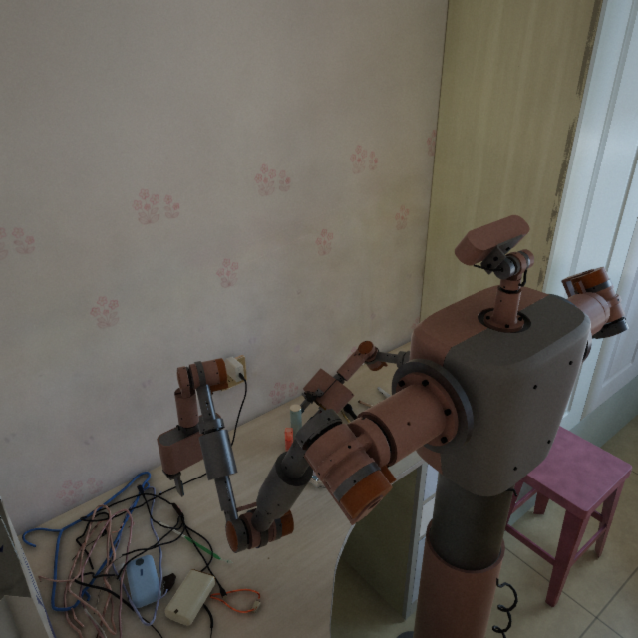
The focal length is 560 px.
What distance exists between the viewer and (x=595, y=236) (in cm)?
175.7

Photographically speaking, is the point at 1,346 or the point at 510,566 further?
the point at 510,566

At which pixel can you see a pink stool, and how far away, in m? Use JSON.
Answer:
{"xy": [575, 473], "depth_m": 1.912}

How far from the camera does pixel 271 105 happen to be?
1.36 metres

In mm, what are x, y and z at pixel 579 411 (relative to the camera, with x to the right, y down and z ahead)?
(1074, 380, 2303)

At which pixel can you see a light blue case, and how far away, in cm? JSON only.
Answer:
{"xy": [145, 592], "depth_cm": 119.7}

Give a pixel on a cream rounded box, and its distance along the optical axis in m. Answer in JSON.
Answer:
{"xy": [193, 596], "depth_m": 1.191}

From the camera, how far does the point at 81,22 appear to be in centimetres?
104.3

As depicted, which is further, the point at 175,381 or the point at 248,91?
the point at 175,381

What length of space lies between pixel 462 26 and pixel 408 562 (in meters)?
1.65

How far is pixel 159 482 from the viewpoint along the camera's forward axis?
4.988ft

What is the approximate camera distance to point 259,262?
5.010 ft

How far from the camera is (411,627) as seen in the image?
76.43 inches

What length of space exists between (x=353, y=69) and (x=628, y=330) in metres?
1.61

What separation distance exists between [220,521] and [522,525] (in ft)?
4.78

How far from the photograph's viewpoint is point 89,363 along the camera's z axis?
131.8 centimetres

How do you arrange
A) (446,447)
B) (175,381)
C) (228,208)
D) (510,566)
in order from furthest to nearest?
(510,566), (175,381), (228,208), (446,447)

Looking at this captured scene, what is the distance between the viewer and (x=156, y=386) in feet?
4.81

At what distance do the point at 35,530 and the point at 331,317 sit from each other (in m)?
1.00

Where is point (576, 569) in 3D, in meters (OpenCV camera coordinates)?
(0.982, 0.955, 2.130)
